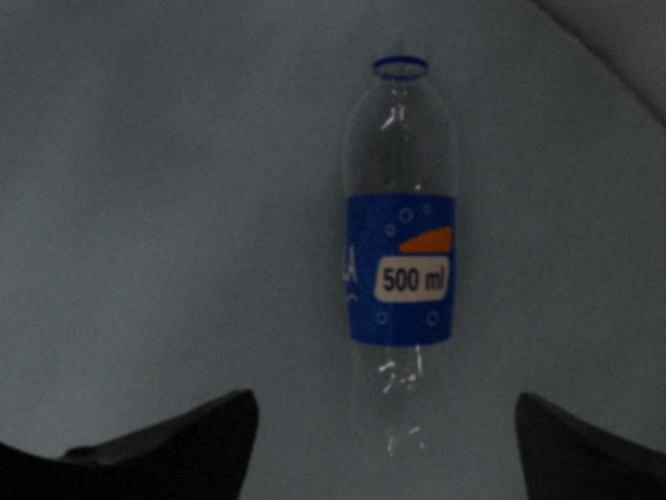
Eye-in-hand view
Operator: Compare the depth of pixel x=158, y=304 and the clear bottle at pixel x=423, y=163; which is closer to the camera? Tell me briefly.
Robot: That would be the clear bottle at pixel x=423, y=163.
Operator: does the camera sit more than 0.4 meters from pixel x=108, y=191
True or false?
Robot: False.
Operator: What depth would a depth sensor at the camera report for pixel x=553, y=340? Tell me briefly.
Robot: Close to 0.270 meters.
